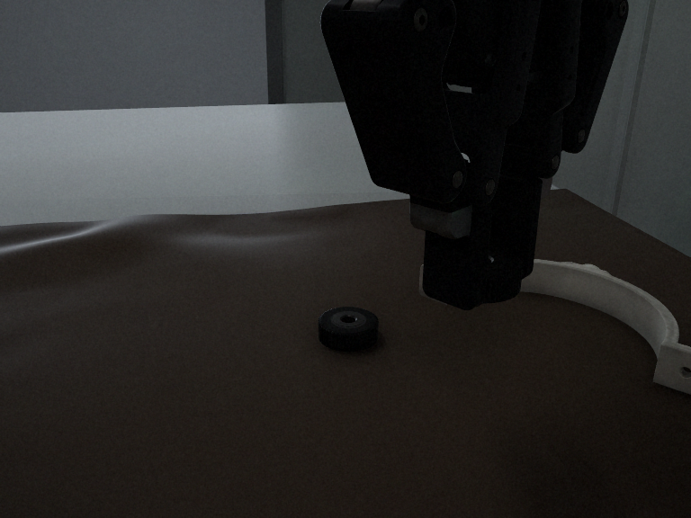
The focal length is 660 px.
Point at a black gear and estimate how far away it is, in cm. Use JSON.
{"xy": [351, 329], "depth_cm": 32.7}
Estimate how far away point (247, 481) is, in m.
0.243
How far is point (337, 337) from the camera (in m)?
0.325
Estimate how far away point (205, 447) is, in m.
0.261
